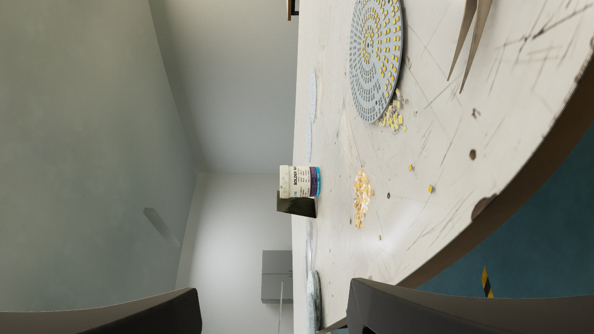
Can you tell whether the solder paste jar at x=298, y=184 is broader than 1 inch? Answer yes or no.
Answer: Yes
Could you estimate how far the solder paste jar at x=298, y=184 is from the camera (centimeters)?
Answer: 46.3 centimeters
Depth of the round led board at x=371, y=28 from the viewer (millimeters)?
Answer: 175 millimeters
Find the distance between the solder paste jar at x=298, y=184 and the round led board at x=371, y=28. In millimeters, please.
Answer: 324 millimeters
